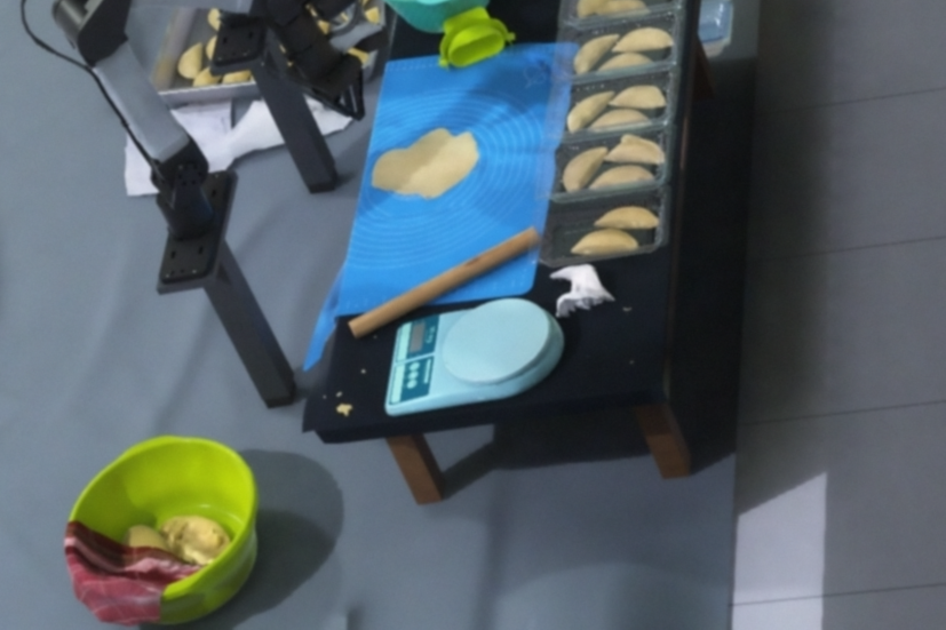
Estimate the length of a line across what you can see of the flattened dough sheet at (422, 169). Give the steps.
Real size ≈ 14.6 cm
Edges: (381, 188), (476, 144)
Apparent size = √((476 − 381)² + (188 − 144)²) = 105 px
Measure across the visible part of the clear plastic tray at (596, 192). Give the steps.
Real size ≈ 19.1 cm
Edges: (533, 192), (670, 192)
Apparent size = 670 − 533 = 137 px
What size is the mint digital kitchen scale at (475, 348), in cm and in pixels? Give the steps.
Real size ≈ 23.4 cm
Edges: (391, 367), (563, 338)
Apparent size = √((563 − 391)² + (367 − 338)²) = 174 px
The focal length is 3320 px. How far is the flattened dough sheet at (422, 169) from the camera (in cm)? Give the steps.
Distance = focal length × real size / apparent size = 3320 × 14.6 / 105 = 461.6 cm
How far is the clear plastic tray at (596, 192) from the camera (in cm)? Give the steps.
Distance = focal length × real size / apparent size = 3320 × 19.1 / 137 = 462.9 cm
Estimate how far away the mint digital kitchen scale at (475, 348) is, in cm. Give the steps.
Distance = focal length × real size / apparent size = 3320 × 23.4 / 174 = 446.5 cm
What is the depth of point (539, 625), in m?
4.13
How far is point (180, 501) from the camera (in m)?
4.55
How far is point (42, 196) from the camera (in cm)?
518.0
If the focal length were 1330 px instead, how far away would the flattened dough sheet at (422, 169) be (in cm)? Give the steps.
Distance = focal length × real size / apparent size = 1330 × 14.6 / 105 = 184.9 cm
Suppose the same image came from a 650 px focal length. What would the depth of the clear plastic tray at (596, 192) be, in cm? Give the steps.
Distance = focal length × real size / apparent size = 650 × 19.1 / 137 = 90.6 cm
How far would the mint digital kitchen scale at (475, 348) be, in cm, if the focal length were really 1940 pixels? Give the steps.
Distance = focal length × real size / apparent size = 1940 × 23.4 / 174 = 260.9 cm
